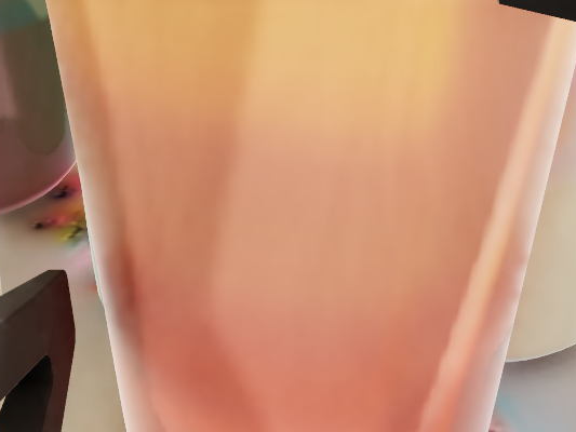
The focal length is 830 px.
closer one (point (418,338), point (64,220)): point (418,338)
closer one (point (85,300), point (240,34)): point (240,34)
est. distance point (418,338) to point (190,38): 5.0 centimetres
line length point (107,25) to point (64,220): 16.8 centimetres
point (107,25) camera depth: 9.1 centimetres
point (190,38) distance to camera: 8.8 centimetres
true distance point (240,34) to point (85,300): 14.9 centimetres
